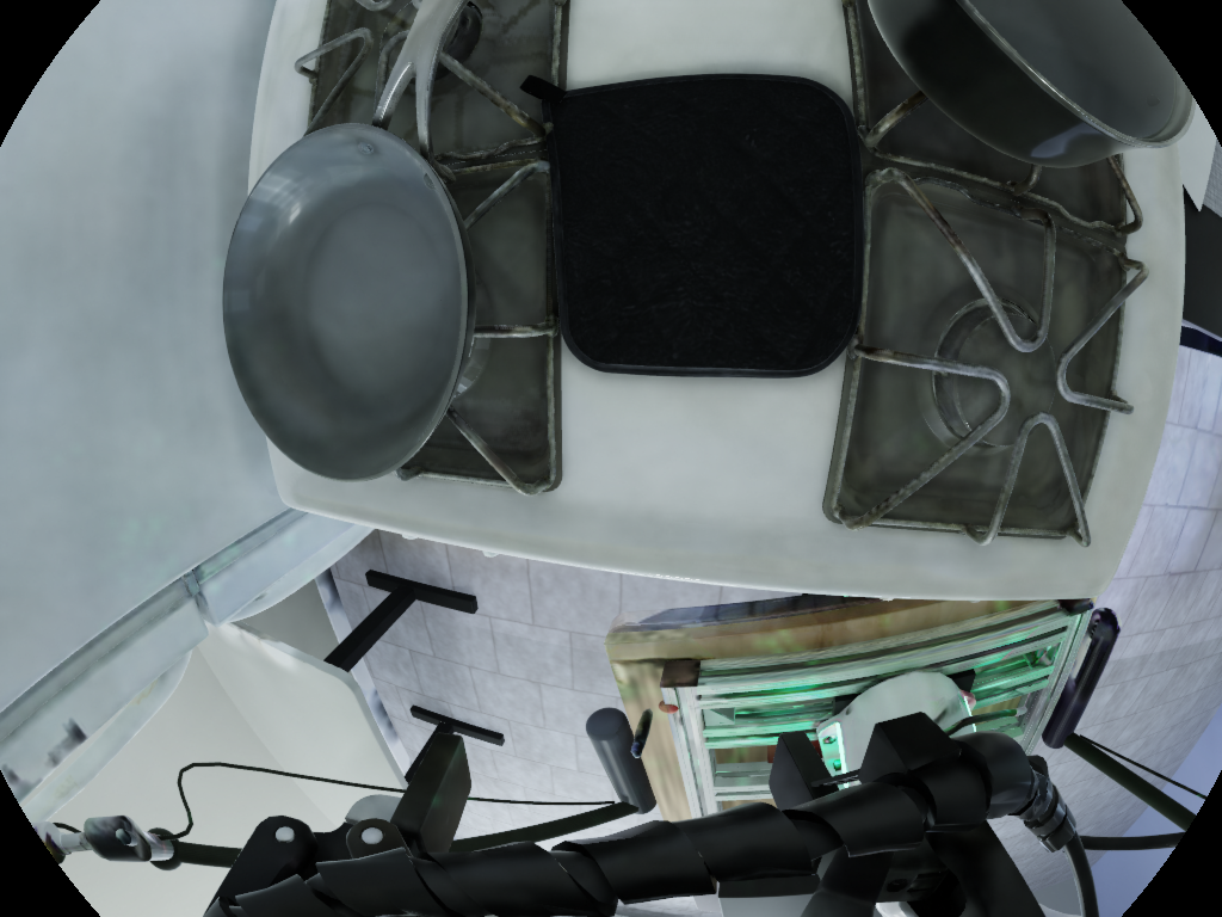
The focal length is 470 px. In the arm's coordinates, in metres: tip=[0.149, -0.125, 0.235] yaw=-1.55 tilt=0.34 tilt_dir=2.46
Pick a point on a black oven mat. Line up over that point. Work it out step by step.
Black oven mat: pixel (673, 272)
Going straight down, the gripper lands at: (682, 489)
Gap right in the image ≈ -0.009 m
Gap up in the image ≈ 0.131 m
Image right, in the arm's axes = (cos(yaw), sin(yaw)) = (cos(-1.55), sin(-1.55)) = (0.021, -1.000)
Image up, in the arm's axes = (-sin(yaw), cos(yaw)) = (1.000, 0.021)
Move = gap right × image right + gap up × image up = -0.009 × (0.021, -1.000) + 0.131 × (1.000, 0.021) = (0.131, 0.012) m
Target = tip + move = (0.149, -0.125) + (0.131, 0.012) = (0.280, -0.113) m
Length of the move = √(0.131² + 0.012²) = 0.132 m
Lined up before moving (within 0.02 m)? 0.132 ≥ 0.02, so no
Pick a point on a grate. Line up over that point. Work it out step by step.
Grate: pixel (892, 176)
Going straight down, the gripper lands at: (682, 489)
Gap right in the image ≈ 0.106 m
Gap up in the image ≈ 0.191 m
Image right, in the arm's axes = (cos(yaw), sin(yaw)) = (cos(-1.55), sin(-1.55)) = (0.021, -1.000)
Image up, in the arm's axes = (-sin(yaw), cos(yaw)) = (1.000, 0.021)
Move = gap right × image right + gap up × image up = 0.106 × (0.021, -1.000) + 0.191 × (1.000, 0.021) = (0.193, -0.102) m
Target = tip + move = (0.149, -0.125) + (0.193, -0.102) = (0.342, -0.227) m
Length of the move = √(0.193² + (-0.102)²) = 0.218 m
Lined up before moving (within 0.02 m)? 0.218 ≥ 0.02, so no
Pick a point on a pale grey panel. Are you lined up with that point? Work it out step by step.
Pale grey panel: pixel (134, 671)
Going straight down, the gripper lands at: (682, 489)
Gap right in the image ≈ -0.407 m
Gap up in the image ≈ -0.123 m
Image right, in the arm's axes = (cos(yaw), sin(yaw)) = (cos(-1.55), sin(-1.55)) = (0.021, -1.000)
Image up, in the arm's axes = (-sin(yaw), cos(yaw)) = (1.000, 0.021)
Move = gap right × image right + gap up × image up = -0.407 × (0.021, -1.000) + (-0.123) × (1.000, 0.021) = (-0.132, 0.404) m
Target = tip + move = (0.149, -0.125) + (-0.132, 0.404) = (0.017, 0.279) m
Length of the move = √((-0.132)² + 0.404²) = 0.425 m
Lined up (within 0.02 m)? 0.425 ≥ 0.02, so no
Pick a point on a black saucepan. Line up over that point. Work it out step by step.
Black saucepan: pixel (980, 104)
Going straight down, the gripper lands at: (682, 489)
Gap right in the image ≈ 0.136 m
Gap up in the image ≈ 0.221 m
Image right, in the arm's axes = (cos(yaw), sin(yaw)) = (cos(-1.55), sin(-1.55)) = (0.021, -1.000)
Image up, in the arm's axes = (-sin(yaw), cos(yaw)) = (1.000, 0.021)
Move = gap right × image right + gap up × image up = 0.136 × (0.021, -1.000) + 0.221 × (1.000, 0.021) = (0.224, -0.131) m
Target = tip + move = (0.149, -0.125) + (0.224, -0.131) = (0.373, -0.256) m
Length of the move = √(0.224² + (-0.131)²) = 0.259 m
Lined up before moving (within 0.02 m)? 0.259 ≥ 0.02, so no
